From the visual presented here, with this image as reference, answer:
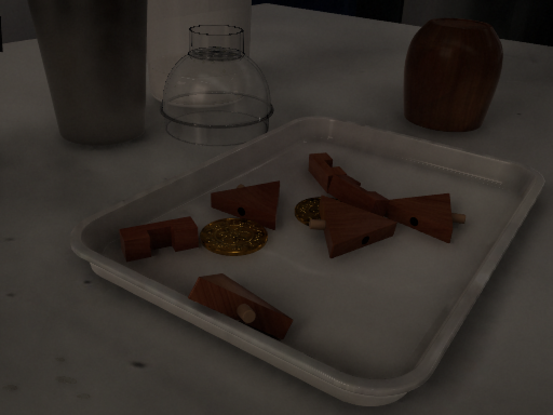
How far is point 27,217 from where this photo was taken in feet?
1.00

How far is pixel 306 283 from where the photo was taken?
0.26m

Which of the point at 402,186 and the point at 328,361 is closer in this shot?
the point at 328,361

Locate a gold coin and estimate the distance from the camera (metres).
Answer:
(251, 240), 0.284 metres

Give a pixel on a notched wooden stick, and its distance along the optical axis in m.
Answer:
[159, 232], 0.273 m

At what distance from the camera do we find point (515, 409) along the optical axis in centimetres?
20.0

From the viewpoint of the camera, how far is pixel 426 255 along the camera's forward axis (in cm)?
28.2

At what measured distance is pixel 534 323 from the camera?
0.795ft

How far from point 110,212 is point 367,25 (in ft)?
2.31

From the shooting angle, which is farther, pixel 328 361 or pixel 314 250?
pixel 314 250

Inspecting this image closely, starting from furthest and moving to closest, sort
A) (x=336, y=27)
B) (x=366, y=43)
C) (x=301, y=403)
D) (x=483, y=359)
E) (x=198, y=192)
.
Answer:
(x=336, y=27), (x=366, y=43), (x=198, y=192), (x=483, y=359), (x=301, y=403)

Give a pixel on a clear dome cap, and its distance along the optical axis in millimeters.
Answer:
(225, 115), 396 millimeters

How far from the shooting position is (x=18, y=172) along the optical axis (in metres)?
0.36

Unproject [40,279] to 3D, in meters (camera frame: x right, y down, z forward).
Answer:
(-0.108, 0.033, 0.257)

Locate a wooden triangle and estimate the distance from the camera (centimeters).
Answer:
[247, 307], 20.9 centimeters

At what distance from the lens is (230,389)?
7.97 inches

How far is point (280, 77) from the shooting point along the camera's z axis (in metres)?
0.58

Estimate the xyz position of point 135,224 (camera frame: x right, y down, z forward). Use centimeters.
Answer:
(-7.3, 0.9, 29.1)

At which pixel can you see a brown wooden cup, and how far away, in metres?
[436, 101], 0.441 metres

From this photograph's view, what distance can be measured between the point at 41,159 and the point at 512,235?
295mm

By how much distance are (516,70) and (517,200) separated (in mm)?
371

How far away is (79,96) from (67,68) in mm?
20
